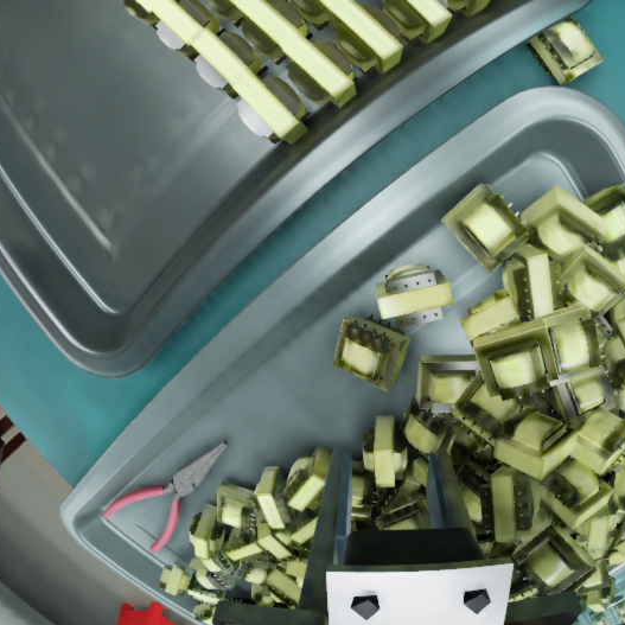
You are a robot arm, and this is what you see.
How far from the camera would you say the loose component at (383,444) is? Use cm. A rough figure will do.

16 centimeters.

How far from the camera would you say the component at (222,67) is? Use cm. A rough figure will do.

10 centimeters.

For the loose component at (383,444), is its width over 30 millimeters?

No.

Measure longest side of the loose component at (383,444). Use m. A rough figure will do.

0.03 meters.

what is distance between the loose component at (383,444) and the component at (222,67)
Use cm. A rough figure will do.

15 centimeters.

